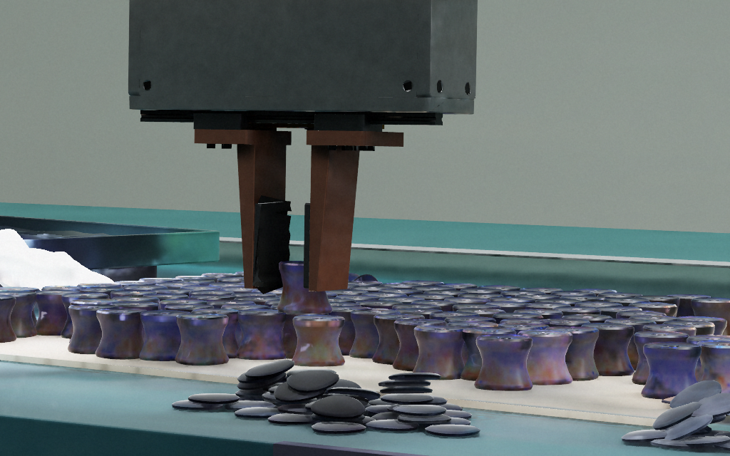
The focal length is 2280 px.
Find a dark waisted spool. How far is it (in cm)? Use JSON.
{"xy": [122, 336], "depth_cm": 102.1}
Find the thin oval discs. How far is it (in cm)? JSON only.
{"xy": [671, 426], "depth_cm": 81.2}
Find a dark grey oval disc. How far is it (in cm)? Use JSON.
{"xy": [280, 393], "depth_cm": 86.0}
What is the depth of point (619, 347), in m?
0.983
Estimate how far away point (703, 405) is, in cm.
81.5
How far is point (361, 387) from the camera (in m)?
0.932
